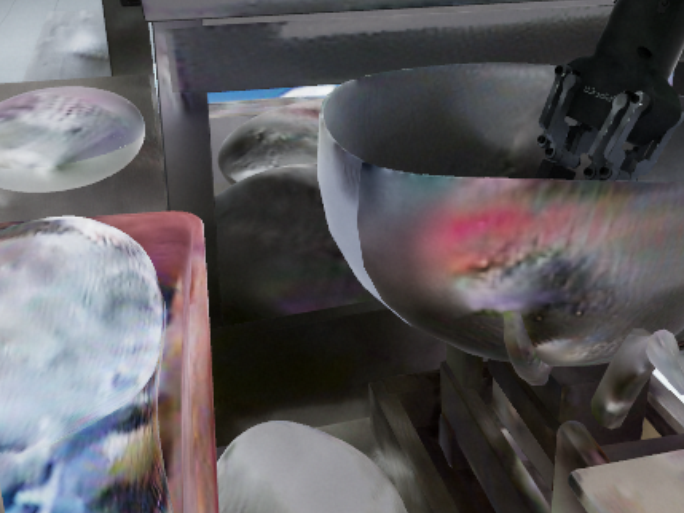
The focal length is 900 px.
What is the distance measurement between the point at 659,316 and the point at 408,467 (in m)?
0.216

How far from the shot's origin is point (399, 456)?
0.655 meters

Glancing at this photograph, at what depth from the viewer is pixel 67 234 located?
0.526 meters

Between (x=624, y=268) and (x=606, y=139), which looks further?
(x=606, y=139)

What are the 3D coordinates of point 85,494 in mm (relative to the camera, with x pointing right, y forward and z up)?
(-109, 390, -102)

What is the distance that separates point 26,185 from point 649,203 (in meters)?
0.441

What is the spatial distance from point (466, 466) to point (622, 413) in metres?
0.176

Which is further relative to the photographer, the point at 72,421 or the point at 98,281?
the point at 98,281

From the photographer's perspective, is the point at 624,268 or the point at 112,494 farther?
the point at 624,268

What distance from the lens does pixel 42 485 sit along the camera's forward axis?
398mm

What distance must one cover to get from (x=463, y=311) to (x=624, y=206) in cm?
11.1

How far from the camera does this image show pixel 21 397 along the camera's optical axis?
431 millimetres

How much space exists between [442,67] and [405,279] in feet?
0.728

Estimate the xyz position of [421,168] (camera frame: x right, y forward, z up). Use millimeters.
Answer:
(61, 684, 67)

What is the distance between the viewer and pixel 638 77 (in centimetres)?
52.0

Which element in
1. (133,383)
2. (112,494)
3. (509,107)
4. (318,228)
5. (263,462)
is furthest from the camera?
(318,228)

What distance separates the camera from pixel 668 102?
51.1 cm

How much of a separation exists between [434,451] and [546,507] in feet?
0.615

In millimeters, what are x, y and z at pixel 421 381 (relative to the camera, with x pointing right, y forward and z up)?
(65, 723, -101)

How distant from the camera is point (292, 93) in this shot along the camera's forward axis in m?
1.661

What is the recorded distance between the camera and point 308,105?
3.887 feet

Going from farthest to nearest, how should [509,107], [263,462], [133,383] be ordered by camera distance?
[509,107]
[263,462]
[133,383]

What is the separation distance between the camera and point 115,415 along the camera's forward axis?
17.14 inches
